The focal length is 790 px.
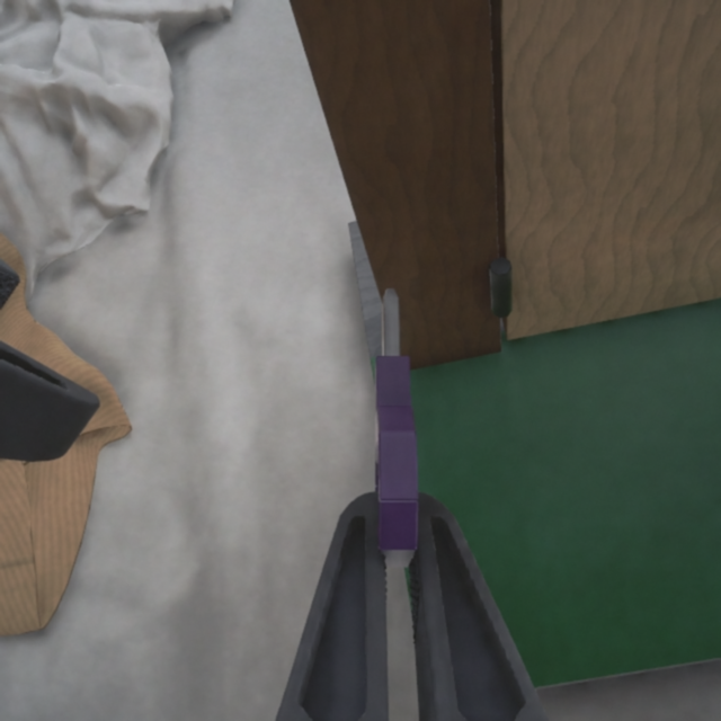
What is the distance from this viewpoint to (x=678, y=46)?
6.44 inches

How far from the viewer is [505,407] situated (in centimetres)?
27.3

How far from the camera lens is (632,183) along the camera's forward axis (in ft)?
0.667

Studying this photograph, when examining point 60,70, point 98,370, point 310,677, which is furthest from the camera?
point 60,70

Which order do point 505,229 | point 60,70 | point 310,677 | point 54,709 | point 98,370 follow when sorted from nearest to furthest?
point 310,677
point 505,229
point 54,709
point 98,370
point 60,70

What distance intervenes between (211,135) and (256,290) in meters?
0.088

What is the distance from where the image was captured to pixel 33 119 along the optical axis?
1.147 ft

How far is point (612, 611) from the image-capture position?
0.239m

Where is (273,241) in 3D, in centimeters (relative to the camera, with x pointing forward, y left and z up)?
(34.2, 3.8, 5.1)

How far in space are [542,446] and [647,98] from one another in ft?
0.408

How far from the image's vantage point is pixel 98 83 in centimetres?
34.9

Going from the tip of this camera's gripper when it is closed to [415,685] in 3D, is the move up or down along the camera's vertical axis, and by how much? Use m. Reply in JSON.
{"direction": "down", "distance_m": 0.077}

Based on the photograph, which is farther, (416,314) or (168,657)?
(168,657)

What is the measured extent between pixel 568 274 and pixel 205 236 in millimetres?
171

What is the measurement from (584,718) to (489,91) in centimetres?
18.8

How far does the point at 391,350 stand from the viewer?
0.474ft

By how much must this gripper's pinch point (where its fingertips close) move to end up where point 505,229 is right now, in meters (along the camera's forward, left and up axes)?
(0.066, -0.033, 0.064)

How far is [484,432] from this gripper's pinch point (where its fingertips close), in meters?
0.128

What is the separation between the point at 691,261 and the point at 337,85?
0.450 feet

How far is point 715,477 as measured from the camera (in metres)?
0.251

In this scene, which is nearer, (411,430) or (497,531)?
(411,430)

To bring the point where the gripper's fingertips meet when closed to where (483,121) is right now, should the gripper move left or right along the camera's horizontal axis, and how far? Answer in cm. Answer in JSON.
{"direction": "right", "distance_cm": 2.1}

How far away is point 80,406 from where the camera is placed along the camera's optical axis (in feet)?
0.398

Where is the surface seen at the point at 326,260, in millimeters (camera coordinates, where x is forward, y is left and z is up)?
(333, 15, 42)

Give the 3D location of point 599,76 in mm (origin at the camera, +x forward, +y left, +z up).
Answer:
(168, -51, 60)

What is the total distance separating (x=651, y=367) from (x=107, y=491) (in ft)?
0.674
